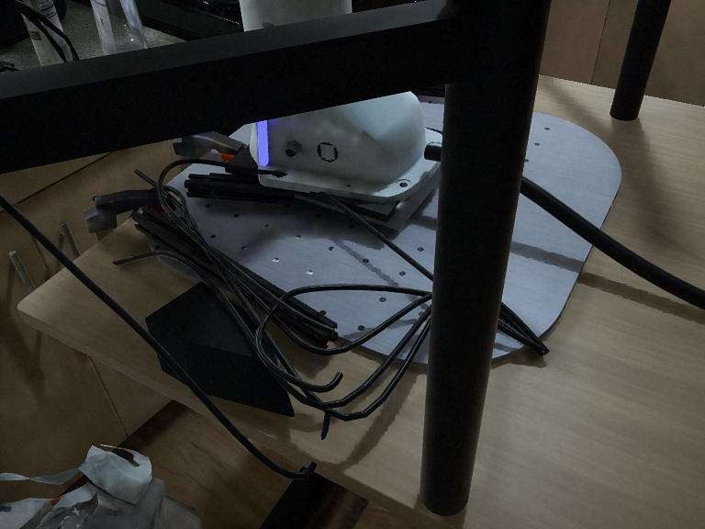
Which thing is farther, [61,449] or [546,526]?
[61,449]

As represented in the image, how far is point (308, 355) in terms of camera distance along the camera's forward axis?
0.565m

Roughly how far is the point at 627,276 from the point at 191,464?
1190 millimetres

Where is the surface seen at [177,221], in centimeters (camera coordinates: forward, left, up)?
(59.1, 15.9, 3.9)

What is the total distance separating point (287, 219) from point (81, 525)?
25.32 inches

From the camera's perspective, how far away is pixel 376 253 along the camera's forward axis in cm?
65.2

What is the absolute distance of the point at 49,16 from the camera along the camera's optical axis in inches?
41.77

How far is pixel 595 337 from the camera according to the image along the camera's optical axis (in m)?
0.567

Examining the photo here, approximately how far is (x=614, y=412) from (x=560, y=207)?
201mm

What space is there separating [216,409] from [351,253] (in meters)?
0.248

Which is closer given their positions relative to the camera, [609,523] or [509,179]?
[509,179]

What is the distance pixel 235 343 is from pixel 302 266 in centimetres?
14.4

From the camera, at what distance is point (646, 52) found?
77.5 centimetres

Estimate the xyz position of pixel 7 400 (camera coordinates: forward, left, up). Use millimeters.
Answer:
(1157, 614, -243)

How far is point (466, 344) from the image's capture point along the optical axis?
0.330 m

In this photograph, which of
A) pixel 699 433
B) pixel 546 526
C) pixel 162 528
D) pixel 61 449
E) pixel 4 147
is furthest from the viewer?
pixel 61 449

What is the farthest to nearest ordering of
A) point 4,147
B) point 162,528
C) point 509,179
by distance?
point 162,528
point 509,179
point 4,147

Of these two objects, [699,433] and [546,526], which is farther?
[699,433]

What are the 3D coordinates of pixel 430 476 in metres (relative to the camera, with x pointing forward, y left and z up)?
(0.427, -0.051, -0.139)

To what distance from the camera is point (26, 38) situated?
3.970 feet

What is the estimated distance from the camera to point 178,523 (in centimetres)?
118.8

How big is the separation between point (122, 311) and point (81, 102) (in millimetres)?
245

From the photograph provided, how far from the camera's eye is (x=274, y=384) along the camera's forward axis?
503mm
